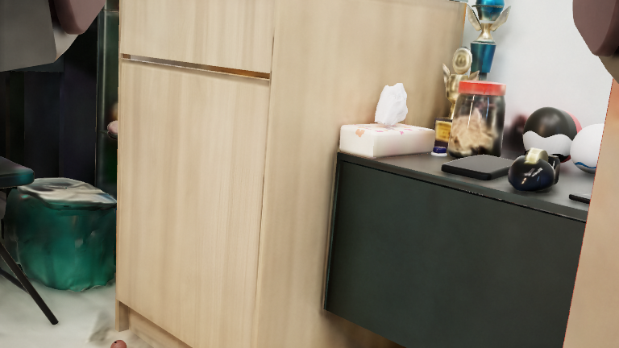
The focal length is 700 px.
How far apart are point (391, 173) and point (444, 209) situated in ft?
0.453

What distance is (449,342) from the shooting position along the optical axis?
1.276 meters

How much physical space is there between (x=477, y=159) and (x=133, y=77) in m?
0.833

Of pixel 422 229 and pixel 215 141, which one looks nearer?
pixel 422 229

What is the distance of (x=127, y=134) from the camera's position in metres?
1.711

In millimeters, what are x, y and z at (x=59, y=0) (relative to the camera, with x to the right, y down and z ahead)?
(-41, -28, 114)

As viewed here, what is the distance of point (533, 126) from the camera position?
1440 mm

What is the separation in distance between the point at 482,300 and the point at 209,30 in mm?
767

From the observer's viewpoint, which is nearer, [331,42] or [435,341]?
[435,341]

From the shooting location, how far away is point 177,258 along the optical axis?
5.233 ft

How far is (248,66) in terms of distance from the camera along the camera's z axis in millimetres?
1380

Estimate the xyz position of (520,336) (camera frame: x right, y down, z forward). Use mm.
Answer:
(352, 271, 1170)

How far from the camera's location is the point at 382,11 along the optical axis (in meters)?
1.469

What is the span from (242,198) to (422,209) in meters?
0.366

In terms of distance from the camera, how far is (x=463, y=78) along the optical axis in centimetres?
156.8

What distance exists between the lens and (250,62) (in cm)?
137.6

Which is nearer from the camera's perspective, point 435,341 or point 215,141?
point 435,341
